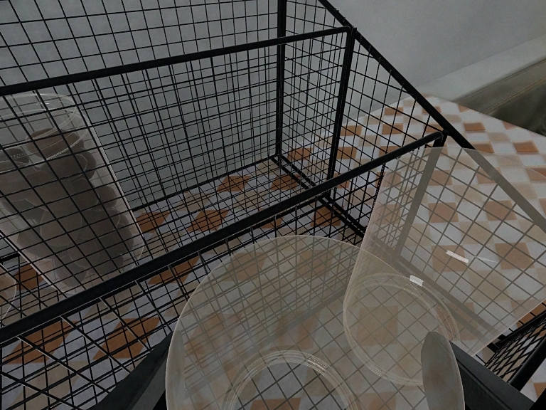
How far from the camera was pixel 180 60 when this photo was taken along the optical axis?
16.0 centimetres

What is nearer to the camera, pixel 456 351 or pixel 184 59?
pixel 456 351

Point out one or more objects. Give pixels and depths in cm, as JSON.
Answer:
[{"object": "black wire rack", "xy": [167, 260], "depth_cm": 10.9}]

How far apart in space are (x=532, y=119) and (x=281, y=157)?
74.8cm

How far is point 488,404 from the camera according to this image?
0.240 ft

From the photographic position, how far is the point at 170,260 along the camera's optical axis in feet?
0.359

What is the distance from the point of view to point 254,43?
0.584 ft

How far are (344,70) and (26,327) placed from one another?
24.3 centimetres

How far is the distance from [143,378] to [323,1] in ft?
0.884

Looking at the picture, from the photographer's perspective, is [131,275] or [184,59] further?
[184,59]

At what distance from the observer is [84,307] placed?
223 millimetres

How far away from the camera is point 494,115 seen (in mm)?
540

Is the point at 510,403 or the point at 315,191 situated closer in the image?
the point at 510,403

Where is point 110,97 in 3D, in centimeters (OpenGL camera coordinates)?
(-8.5, 5.6, -15.2)

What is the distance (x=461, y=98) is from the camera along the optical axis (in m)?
0.547

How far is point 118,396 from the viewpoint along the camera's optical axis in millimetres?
72

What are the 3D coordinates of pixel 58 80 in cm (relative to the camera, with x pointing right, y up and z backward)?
(-10.0, 5.8, -13.5)

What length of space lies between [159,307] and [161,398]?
0.124 ft
